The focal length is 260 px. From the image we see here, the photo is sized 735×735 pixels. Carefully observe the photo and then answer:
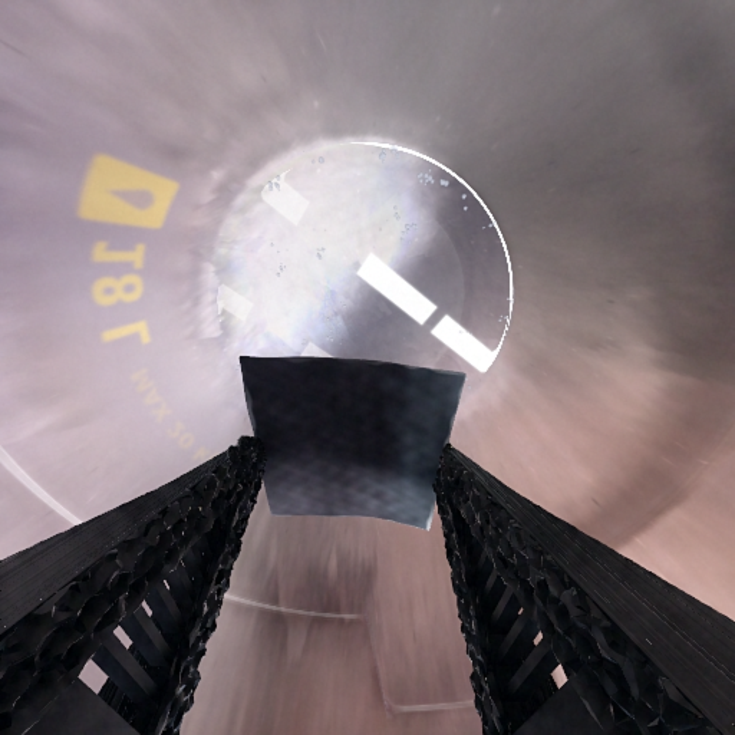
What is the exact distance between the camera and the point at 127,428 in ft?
0.504

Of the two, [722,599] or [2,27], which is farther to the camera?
[722,599]

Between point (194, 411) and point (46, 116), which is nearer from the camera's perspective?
point (46, 116)

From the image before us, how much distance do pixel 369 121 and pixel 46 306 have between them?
7.36 inches

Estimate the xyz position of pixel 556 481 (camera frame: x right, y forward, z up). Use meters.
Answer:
(0.118, 0.161, -0.072)

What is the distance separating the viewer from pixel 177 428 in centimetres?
18.3

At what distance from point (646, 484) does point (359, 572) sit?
17.7 cm

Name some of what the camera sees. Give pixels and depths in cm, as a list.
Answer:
- blue-grey square (379, 415): 8.7 cm

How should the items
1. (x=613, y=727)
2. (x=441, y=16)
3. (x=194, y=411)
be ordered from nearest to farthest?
(x=613, y=727) < (x=441, y=16) < (x=194, y=411)

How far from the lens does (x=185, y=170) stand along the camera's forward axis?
0.438 ft

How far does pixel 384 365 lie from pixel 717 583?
15.7cm

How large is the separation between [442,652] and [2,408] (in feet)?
0.798

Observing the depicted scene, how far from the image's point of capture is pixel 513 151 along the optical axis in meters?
0.129

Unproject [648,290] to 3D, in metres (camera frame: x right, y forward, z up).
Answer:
(0.124, 0.114, 0.034)

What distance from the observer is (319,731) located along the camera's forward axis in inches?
5.09

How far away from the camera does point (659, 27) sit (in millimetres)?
65

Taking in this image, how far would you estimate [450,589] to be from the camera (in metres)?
0.165

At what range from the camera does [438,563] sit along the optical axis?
17.9 cm
